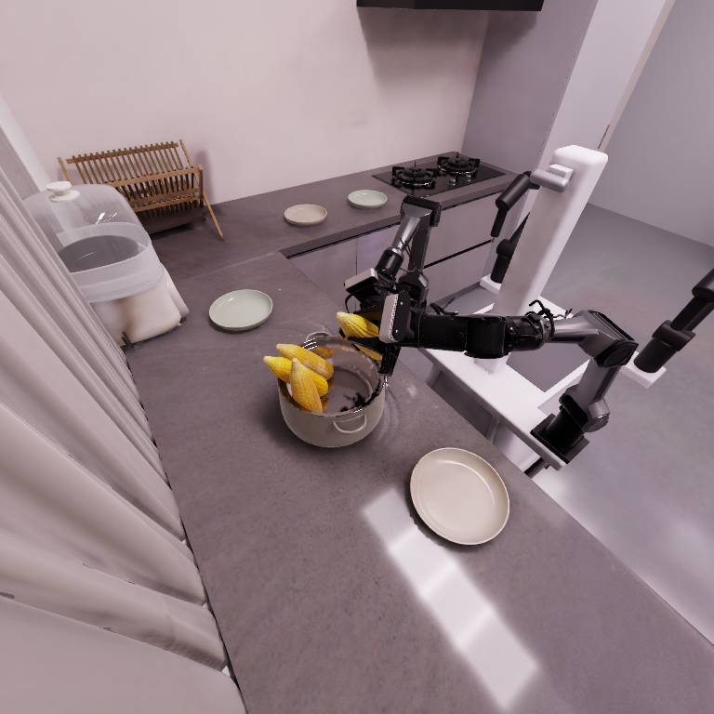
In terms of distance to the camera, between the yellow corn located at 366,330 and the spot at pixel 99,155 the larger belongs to the spot at pixel 99,155.
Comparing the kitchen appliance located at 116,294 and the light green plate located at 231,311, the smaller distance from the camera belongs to the kitchen appliance.
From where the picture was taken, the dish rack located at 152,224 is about 144 cm away.
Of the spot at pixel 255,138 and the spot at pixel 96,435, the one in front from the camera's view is the spot at pixel 96,435.
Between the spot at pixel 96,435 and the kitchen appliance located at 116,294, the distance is 57 cm.
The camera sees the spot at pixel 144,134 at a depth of 142 cm.
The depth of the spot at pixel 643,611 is 59 cm.
